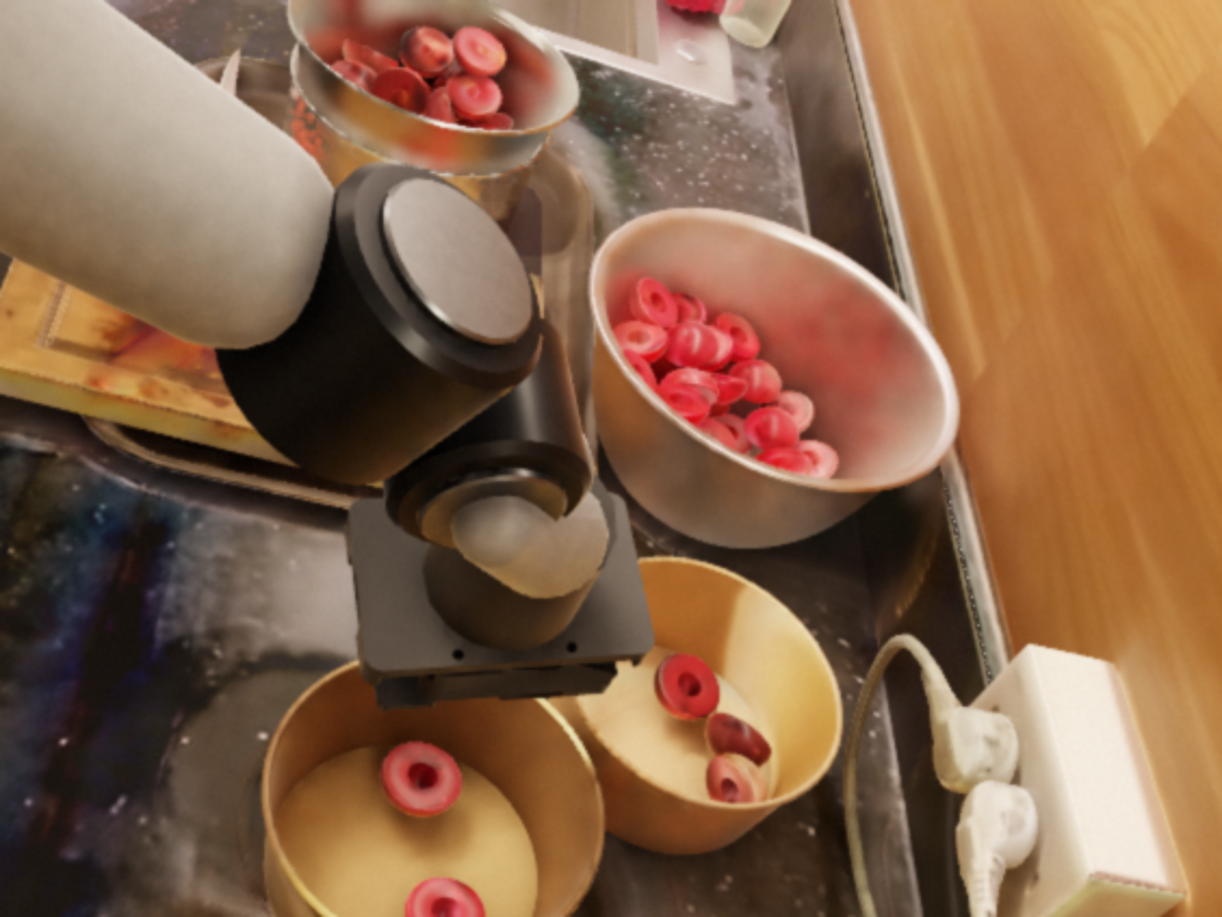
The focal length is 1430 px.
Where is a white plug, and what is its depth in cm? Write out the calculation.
Position in the image: (1010, 829)
Endpoints: (958, 850), (1021, 862)
Apparent size = sqrt((1021 - 958)^2 + (862 - 850)^2) = 64 px
Real size: about 2.5 cm
Distance = focal length * real size / apparent size = 1430 * 2.5 / 64 = 55.9 cm
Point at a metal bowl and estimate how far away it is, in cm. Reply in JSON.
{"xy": [846, 350], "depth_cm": 87.2}
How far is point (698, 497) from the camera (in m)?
0.750
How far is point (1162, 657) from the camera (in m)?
0.602
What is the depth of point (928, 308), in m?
0.898
